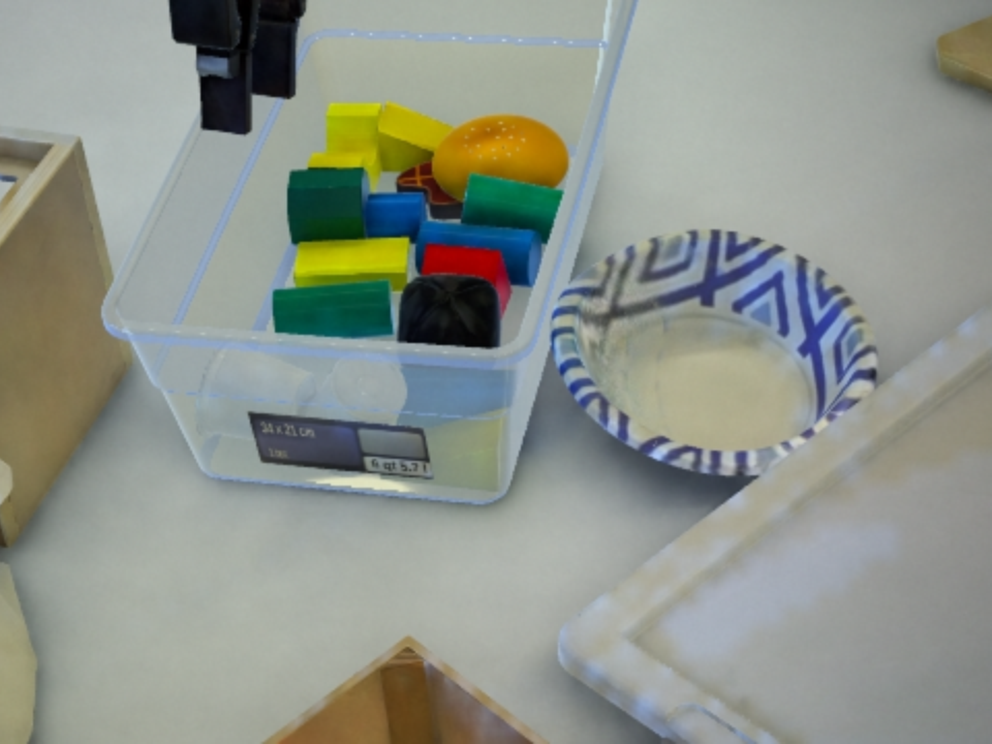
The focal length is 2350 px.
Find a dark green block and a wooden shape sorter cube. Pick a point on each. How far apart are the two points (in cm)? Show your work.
Dark green block: pixel (321, 207), depth ≈ 122.9 cm
Wooden shape sorter cube: pixel (13, 317), depth ≈ 108.2 cm
Gap across the image ≈ 15.3 cm
Depth gap = 122.9 − 108.2 = 14.7 cm
Straight-line distance = √(gap across the image² + depth gap²) = √(15.3² + 14.7²) = 21.2 cm
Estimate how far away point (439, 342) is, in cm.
112.5
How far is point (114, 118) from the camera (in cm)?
138.0
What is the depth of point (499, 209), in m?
1.210
